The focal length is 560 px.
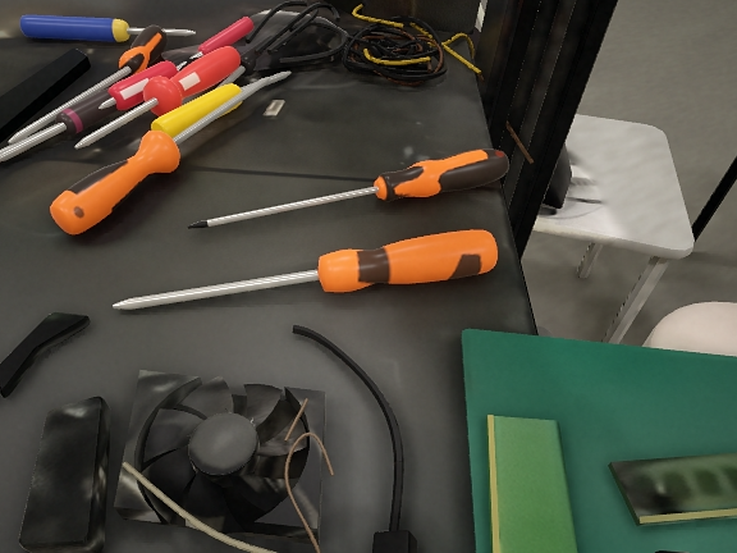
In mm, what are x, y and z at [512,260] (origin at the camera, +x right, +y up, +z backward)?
(102, 11, -410)

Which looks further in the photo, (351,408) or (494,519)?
(351,408)

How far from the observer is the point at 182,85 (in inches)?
20.09

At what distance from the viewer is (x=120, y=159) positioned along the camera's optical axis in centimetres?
46.2

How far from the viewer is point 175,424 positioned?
11.03 inches

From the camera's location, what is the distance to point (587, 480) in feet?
0.928

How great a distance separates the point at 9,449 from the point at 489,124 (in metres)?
0.532

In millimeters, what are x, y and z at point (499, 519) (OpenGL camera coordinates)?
(59, -110, -261)

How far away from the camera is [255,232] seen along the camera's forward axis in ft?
1.342

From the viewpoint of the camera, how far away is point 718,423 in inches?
12.36

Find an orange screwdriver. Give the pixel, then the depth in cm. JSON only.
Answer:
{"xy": [431, 176], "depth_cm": 43.7}

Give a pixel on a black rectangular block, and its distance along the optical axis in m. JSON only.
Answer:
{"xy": [60, 520], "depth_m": 0.240}

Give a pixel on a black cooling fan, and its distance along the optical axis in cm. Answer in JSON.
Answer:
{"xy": [227, 469], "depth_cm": 26.0}

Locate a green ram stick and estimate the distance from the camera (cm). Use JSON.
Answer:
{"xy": [724, 483], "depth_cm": 28.4}

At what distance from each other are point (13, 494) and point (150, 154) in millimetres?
260

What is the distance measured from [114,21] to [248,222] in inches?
14.39

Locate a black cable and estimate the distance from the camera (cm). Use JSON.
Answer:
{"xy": [388, 544], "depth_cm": 25.3}

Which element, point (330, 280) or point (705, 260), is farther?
point (705, 260)

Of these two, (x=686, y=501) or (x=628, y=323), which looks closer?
(x=686, y=501)

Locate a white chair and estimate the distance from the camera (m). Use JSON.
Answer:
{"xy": [622, 191], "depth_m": 1.054}

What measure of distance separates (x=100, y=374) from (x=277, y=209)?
0.552ft

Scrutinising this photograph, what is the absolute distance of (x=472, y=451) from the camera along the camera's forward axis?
11.34 inches

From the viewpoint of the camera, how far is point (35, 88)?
514 mm
